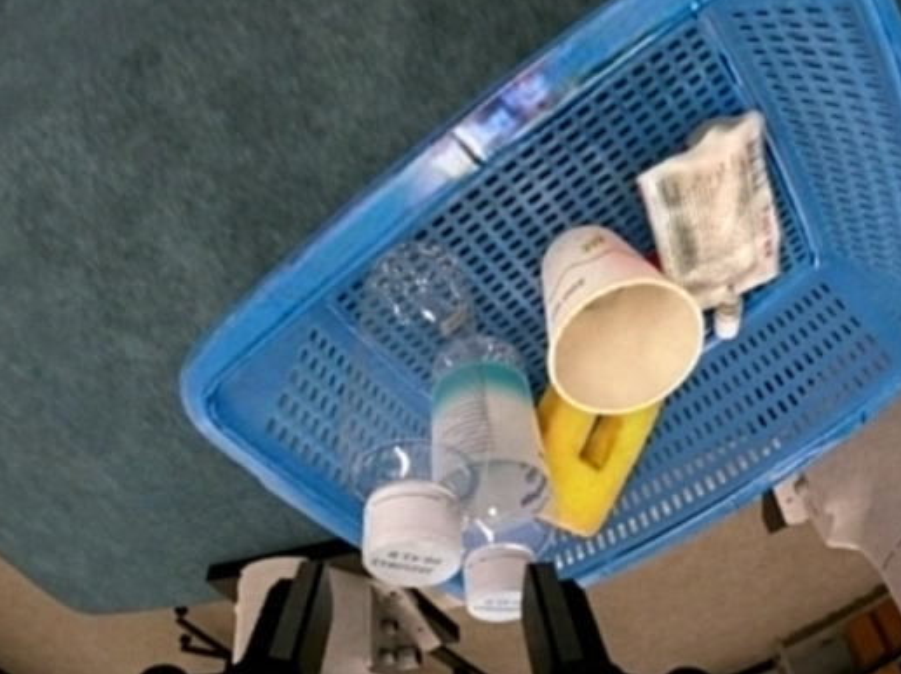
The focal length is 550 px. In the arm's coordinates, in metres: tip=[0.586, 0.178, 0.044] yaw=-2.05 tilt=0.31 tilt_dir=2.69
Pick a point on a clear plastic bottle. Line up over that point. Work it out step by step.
Clear plastic bottle: at (415, 310)
Going straight down, the gripper lands at: (426, 546)
Gap right in the picture ≈ -0.004 m
Gap up in the picture ≈ 0.017 m
Picture right, in the arm's axes = (cos(yaw), sin(yaw)) = (cos(-2.05), sin(-2.05)) = (-0.461, -0.887)
Picture up, in the arm's axes = (-sin(yaw), cos(yaw)) = (0.887, -0.461)
Move = gap right × picture right + gap up × picture up = -0.004 × (-0.461, -0.887) + 0.017 × (0.887, -0.461) = (0.017, -0.004) m
Goal = tip + move = (0.586, 0.178) + (0.017, -0.004) = (0.603, 0.174) m
Distance to move = √(0.017² + (-0.004)²) = 0.017 m
Lined up before the move (within 0.02 m)? 0.017 < 0.02, so yes
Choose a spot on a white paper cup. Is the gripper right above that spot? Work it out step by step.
White paper cup: at (603, 326)
Going straight down, the gripper lands at: (426, 546)
Gap right in the picture ≈ 0.096 m
Gap up in the picture ≈ -0.029 m, after correcting for the viewing angle (in raw pixels, the point is above the landing spot)
Picture right, in the arm's axes = (cos(yaw), sin(yaw)) = (cos(-2.05), sin(-2.05)) = (-0.461, -0.887)
Picture up, in the arm's axes = (-sin(yaw), cos(yaw)) = (0.887, -0.461)
Move = gap right × picture right + gap up × picture up = 0.096 × (-0.461, -0.887) + (-0.029) × (0.887, -0.461) = (-0.070, -0.072) m
Goal = tip + move = (0.586, 0.178) + (-0.070, -0.072) = (0.516, 0.106) m
Distance to move = √((-0.070)² + (-0.072)²) = 0.100 m
Lined up (within 0.02 m)? 0.100 ≥ 0.02, so no
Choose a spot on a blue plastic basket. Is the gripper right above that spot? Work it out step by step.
Blue plastic basket: at (549, 89)
Going straight down, the gripper lands at: (426, 546)
Gap right in the picture ≈ 0.038 m
Gap up in the picture ≈ 0.109 m
Picture right, in the arm's axes = (cos(yaw), sin(yaw)) = (cos(-2.05), sin(-2.05)) = (-0.461, -0.887)
Picture up, in the arm's axes = (-sin(yaw), cos(yaw)) = (0.887, -0.461)
Move = gap right × picture right + gap up × picture up = 0.038 × (-0.461, -0.887) + 0.109 × (0.887, -0.461) = (0.079, -0.084) m
Goal = tip + move = (0.586, 0.178) + (0.079, -0.084) = (0.665, 0.094) m
Distance to move = √(0.079² + (-0.084)²) = 0.115 m
Lined up (within 0.02 m)? 0.115 ≥ 0.02, so no
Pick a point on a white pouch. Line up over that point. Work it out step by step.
White pouch: at (718, 190)
Going straight down, the gripper lands at: (426, 546)
Gap right in the picture ≈ 0.145 m
Gap up in the picture ≈ 0.054 m
Picture right, in the arm's axes = (cos(yaw), sin(yaw)) = (cos(-2.05), sin(-2.05)) = (-0.461, -0.887)
Picture up, in the arm's axes = (-sin(yaw), cos(yaw)) = (0.887, -0.461)
Move = gap right × picture right + gap up × picture up = 0.145 × (-0.461, -0.887) + 0.054 × (0.887, -0.461) = (-0.019, -0.154) m
Goal = tip + move = (0.586, 0.178) + (-0.019, -0.154) = (0.567, 0.024) m
Distance to move = √((-0.019)² + (-0.154)²) = 0.155 m
Lined up before the move (within 0.02 m)? 0.155 ≥ 0.02, so no
